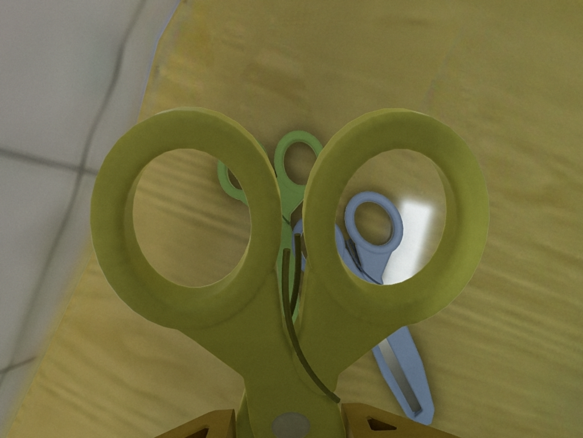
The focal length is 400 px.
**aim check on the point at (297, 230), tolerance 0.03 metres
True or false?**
True

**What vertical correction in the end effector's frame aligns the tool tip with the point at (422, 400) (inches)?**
3.7 down

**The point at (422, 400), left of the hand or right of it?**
right

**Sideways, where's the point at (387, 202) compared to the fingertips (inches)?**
2.3 to the right

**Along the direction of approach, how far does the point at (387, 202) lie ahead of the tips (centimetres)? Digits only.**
14.3

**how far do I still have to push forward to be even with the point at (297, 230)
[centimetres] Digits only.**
14.3

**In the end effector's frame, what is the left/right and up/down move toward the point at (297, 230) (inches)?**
0.4 to the right, then 0.5 down

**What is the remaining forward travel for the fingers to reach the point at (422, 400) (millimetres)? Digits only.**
99

